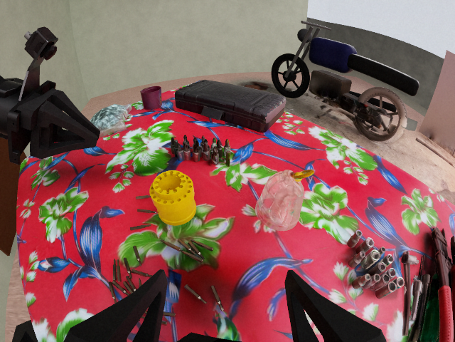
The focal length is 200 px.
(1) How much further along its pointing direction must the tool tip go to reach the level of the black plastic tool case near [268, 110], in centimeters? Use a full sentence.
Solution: In the gripper's forward direction, the gap from the tips to the black plastic tool case near [268, 110] measures 29.9 centimeters.
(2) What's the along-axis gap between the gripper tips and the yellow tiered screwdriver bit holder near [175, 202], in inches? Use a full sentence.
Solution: Looking down the gripper's axis, the fingertips are behind the yellow tiered screwdriver bit holder near [175, 202] by 3.6 inches.
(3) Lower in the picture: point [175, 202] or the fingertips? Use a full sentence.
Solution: In the picture, the fingertips appear lower than point [175, 202].
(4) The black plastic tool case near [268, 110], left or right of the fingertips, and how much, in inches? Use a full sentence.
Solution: The lateral move that lines the hand up with the black plastic tool case near [268, 110] is 3.1 inches to the right.
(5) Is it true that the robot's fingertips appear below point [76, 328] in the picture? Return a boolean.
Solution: False.
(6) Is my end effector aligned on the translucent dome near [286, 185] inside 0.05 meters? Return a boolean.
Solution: false
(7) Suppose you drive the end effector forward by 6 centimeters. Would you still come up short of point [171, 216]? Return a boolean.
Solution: true
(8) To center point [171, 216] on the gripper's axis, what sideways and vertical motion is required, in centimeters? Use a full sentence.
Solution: To line the gripper up with point [171, 216] in its own frame, it should move 6.2 centimeters to the left and 1.7 centimeters down.
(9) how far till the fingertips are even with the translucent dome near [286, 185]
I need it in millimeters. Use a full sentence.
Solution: The translucent dome near [286, 185] lies ahead of the gripper tips, along the gripper axis, by 96 millimeters.
